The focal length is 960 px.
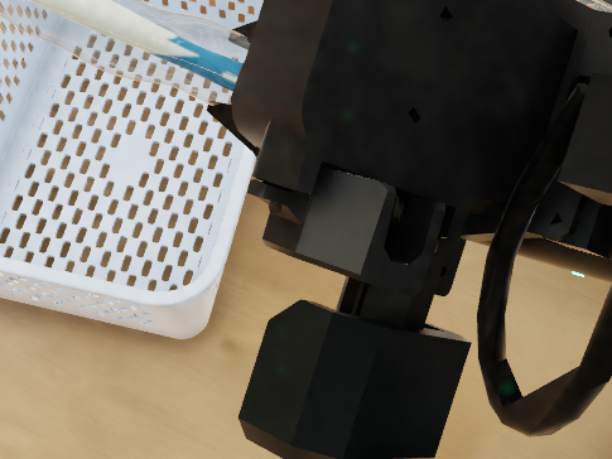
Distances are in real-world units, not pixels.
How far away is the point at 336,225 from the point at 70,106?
36.5 centimetres

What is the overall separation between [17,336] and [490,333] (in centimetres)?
32.1

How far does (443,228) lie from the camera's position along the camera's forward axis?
0.191 meters

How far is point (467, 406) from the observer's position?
17.86 inches

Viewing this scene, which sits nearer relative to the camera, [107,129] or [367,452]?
[367,452]

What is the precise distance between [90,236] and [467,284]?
19.1cm

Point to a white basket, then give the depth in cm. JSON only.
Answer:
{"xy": [25, 127], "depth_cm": 50.4}

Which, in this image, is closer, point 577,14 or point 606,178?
point 606,178

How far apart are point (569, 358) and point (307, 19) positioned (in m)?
0.333

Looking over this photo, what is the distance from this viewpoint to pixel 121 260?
47.5 centimetres

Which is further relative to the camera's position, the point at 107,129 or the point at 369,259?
the point at 107,129

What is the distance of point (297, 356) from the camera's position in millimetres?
229

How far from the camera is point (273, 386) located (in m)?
0.232

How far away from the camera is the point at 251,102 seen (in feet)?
0.614

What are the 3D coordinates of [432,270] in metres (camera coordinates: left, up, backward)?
(-0.033, -0.011, -0.246)

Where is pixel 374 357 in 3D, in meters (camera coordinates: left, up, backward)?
(-0.016, -0.030, -0.226)

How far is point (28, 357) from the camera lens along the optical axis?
0.458 metres

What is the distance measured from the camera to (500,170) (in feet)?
0.636
